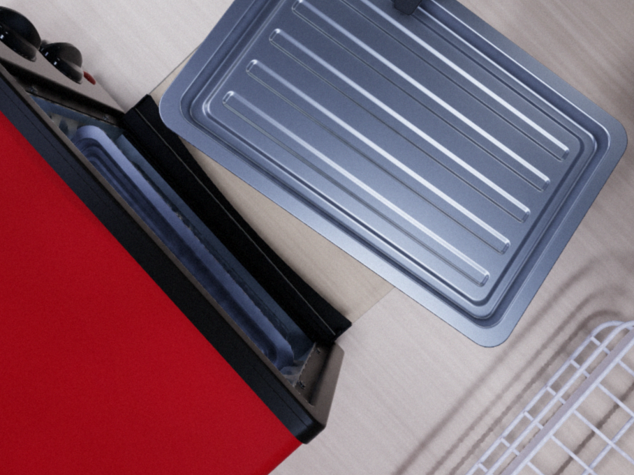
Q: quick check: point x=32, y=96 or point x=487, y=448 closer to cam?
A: Point x=32, y=96 is nearer.
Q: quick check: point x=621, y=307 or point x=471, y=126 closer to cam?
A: Point x=471, y=126 is nearer.
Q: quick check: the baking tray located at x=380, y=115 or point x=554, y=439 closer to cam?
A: The baking tray located at x=380, y=115 is nearer.
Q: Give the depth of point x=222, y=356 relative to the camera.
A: It's roughly 27.9 cm from the lens.
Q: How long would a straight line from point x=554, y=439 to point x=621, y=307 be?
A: The distance is about 11.8 cm.
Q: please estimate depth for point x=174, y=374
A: I'd say 28.3 cm.
